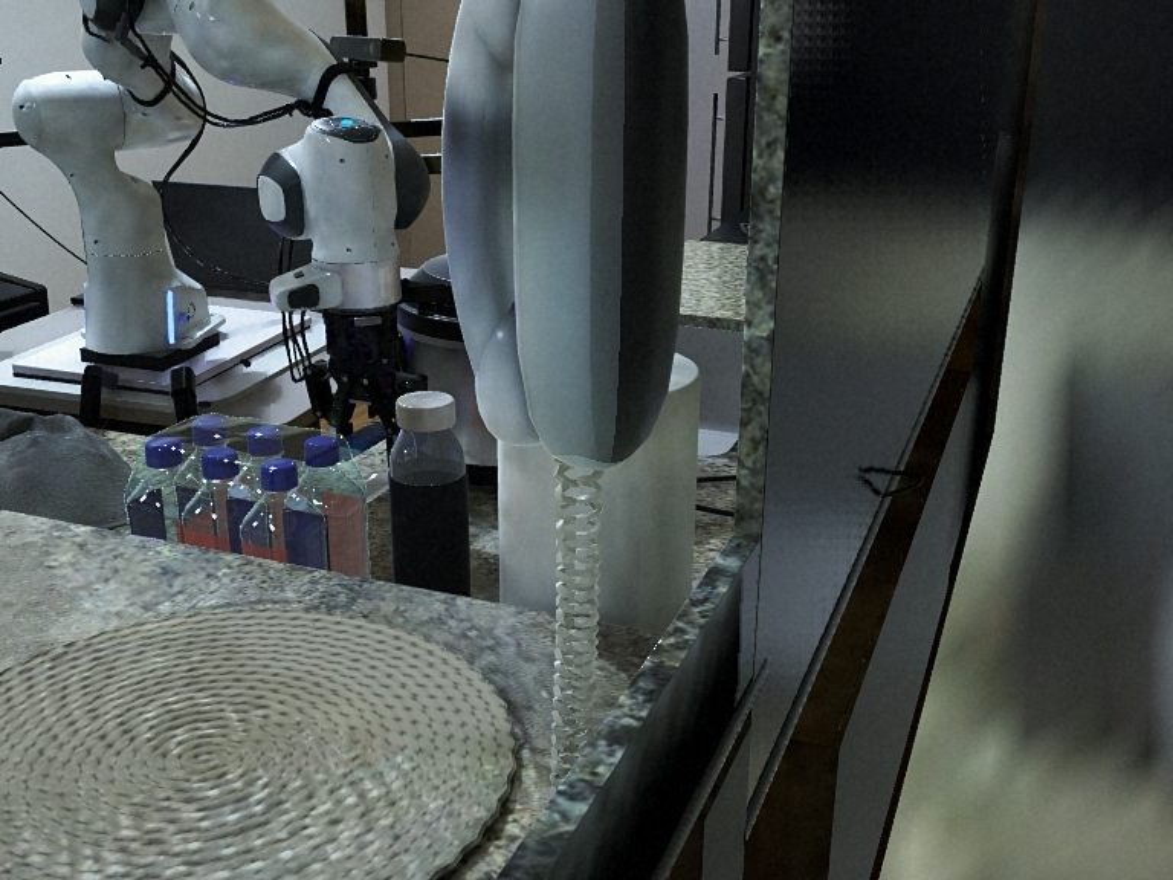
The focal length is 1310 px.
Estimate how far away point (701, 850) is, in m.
0.823
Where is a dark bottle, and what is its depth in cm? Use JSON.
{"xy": [442, 488], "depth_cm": 110.8}
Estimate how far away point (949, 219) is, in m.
1.836
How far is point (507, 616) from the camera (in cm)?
98.3
